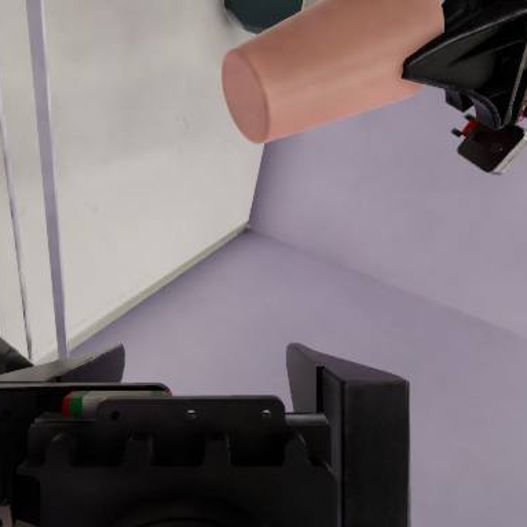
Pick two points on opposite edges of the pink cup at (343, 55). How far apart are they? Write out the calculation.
Physical span ~ 14.5 cm
Edge pixels: (223, 93), (444, 24)
Apparent span = sqrt((444 - 223)**2 + (93 - 24)**2) = 232 px
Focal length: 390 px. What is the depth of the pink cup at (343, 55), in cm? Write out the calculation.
Depth = focal length * physical span / apparent span = 390 * 14.5 / 232 = 24.4 cm
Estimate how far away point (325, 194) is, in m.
0.83
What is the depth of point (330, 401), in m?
0.13
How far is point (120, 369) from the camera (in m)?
0.19
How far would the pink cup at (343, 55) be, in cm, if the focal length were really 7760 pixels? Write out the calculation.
Depth = focal length * physical span / apparent span = 7760 * 14.5 / 232 = 485.0 cm
